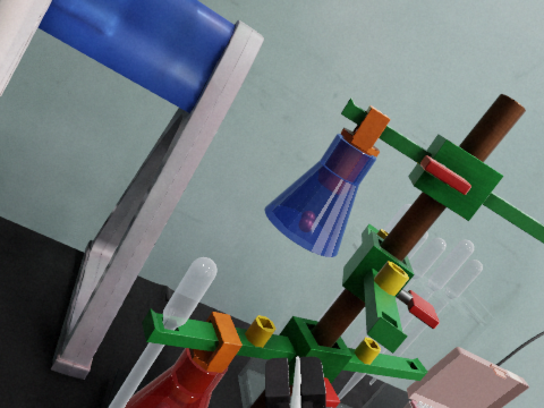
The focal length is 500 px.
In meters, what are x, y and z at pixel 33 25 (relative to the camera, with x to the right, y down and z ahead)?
(-0.136, -0.102, 0.291)

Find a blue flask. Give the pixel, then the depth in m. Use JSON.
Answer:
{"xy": [324, 224], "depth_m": 0.278}

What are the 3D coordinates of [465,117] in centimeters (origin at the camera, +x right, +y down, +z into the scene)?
(32.5, -14.6, 83.7)

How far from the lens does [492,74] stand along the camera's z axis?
2.655ft

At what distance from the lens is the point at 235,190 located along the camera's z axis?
0.832 meters

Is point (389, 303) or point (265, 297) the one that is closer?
point (389, 303)

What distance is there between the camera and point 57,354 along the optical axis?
0.368 m

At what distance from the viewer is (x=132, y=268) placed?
363 millimetres

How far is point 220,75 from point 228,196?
1.628 ft

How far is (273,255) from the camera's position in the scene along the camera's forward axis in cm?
90.1

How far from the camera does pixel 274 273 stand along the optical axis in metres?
0.919

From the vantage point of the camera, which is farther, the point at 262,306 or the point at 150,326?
the point at 262,306

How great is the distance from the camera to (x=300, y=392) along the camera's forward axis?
6.33 inches

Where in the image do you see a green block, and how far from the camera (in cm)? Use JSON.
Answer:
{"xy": [370, 273], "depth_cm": 27.6}

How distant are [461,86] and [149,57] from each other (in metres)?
0.621

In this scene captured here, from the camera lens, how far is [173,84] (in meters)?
0.345

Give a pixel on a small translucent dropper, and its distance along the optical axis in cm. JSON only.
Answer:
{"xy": [183, 303], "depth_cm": 24.9}

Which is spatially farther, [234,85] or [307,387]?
[234,85]

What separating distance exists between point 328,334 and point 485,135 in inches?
5.76

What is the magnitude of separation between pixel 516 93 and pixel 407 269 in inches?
26.88

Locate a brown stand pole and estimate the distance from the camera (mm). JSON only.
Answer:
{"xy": [503, 108], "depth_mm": 260}
